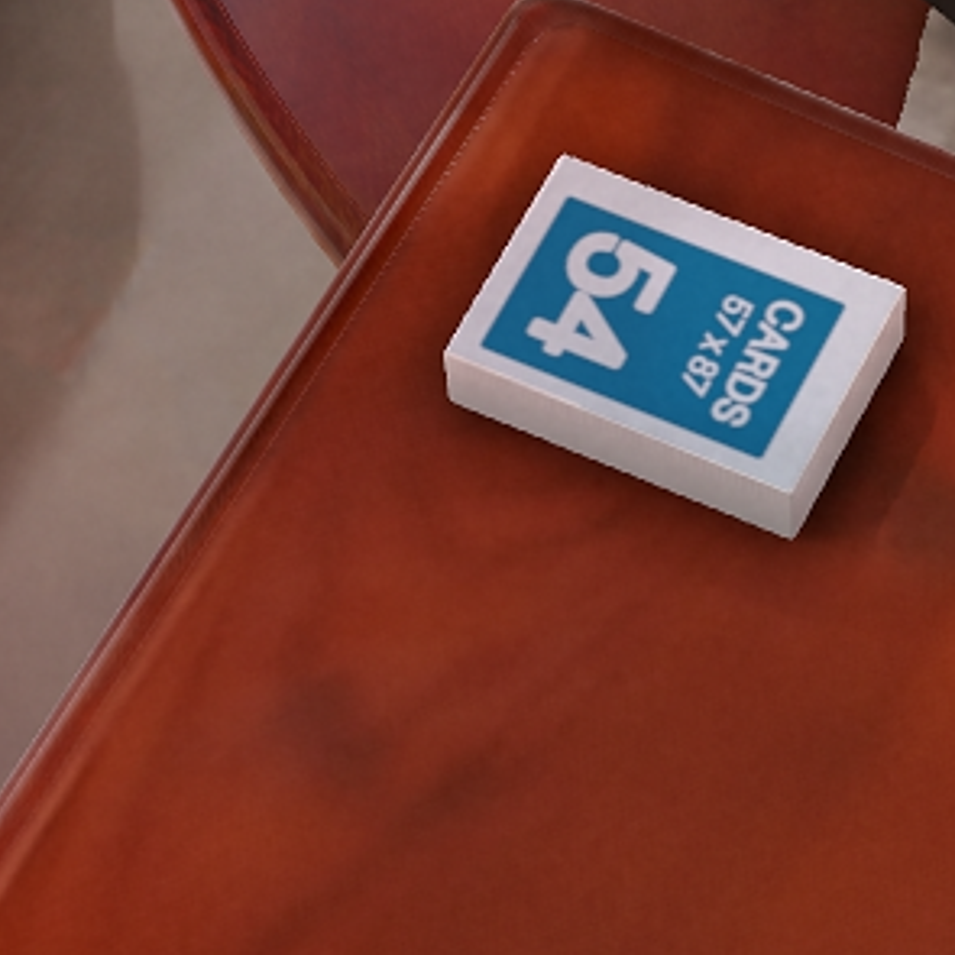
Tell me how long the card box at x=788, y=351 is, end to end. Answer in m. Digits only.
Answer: 0.080
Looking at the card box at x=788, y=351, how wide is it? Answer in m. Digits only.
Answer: 0.057
